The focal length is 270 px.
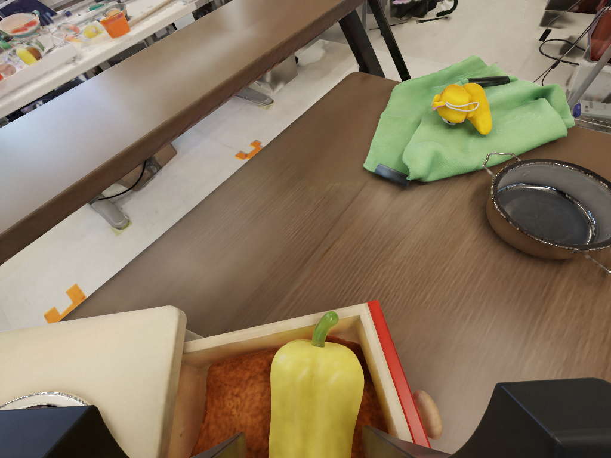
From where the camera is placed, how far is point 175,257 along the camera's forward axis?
0.29 metres

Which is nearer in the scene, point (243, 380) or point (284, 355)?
point (284, 355)

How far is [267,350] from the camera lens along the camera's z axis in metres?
0.17

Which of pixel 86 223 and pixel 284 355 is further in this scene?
pixel 86 223

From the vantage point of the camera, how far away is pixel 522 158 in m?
0.30

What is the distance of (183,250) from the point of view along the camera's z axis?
296 millimetres

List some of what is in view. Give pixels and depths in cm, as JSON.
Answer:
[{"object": "yellow pepper", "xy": [300, 376], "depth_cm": 11.7}, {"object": "silver pot", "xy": [537, 202], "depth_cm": 26.4}]

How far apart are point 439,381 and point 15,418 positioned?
22.8 cm

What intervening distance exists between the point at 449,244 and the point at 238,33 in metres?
0.30

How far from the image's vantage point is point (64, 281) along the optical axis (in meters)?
1.17

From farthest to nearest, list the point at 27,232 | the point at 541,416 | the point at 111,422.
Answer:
the point at 27,232 > the point at 111,422 > the point at 541,416

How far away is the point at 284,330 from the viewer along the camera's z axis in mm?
143

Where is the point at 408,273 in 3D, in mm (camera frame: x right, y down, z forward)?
(94, 41, 245)

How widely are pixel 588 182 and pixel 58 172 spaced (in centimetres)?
43.2

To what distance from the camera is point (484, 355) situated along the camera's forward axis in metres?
0.20

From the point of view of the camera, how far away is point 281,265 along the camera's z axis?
0.27 m

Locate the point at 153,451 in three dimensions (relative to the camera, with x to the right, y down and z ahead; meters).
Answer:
(-0.061, 0.089, 0.107)

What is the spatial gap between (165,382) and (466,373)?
0.20 metres
